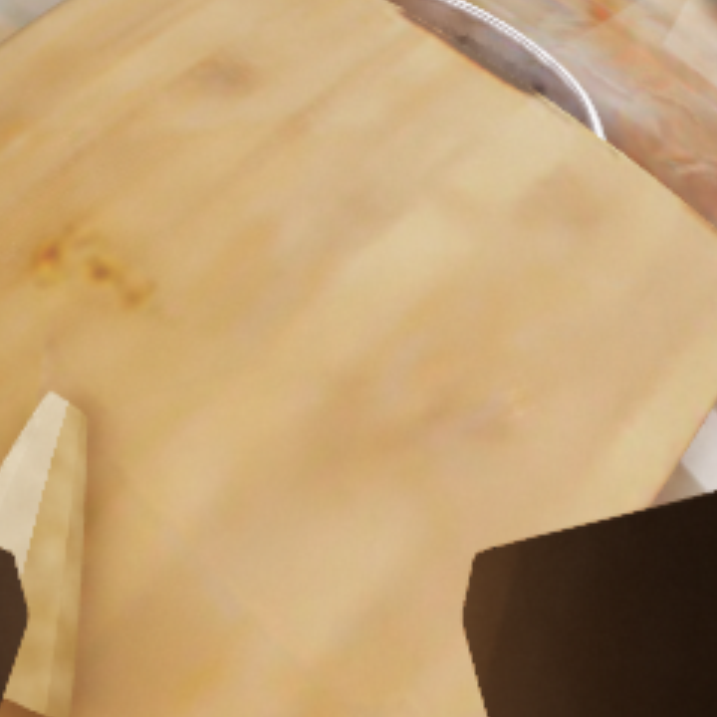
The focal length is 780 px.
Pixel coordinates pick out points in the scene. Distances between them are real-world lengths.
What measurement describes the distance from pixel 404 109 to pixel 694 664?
0.20 m

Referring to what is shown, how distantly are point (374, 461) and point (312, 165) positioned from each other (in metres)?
0.09

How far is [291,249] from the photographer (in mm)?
199

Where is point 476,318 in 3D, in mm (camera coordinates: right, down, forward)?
(30, -11, 196)

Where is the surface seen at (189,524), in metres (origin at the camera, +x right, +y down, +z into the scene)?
(-0.037, 0.036, 0.165)

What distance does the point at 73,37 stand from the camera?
0.747 ft

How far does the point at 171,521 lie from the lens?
0.17m

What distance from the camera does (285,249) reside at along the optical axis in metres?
0.20

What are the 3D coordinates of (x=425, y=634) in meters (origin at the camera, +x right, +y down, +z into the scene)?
(0.015, 0.060, 0.161)

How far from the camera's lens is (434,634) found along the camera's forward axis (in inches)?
6.34

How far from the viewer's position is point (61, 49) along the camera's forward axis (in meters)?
0.23

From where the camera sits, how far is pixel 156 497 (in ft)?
0.55

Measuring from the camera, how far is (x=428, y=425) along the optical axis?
182mm

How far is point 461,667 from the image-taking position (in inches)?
6.24
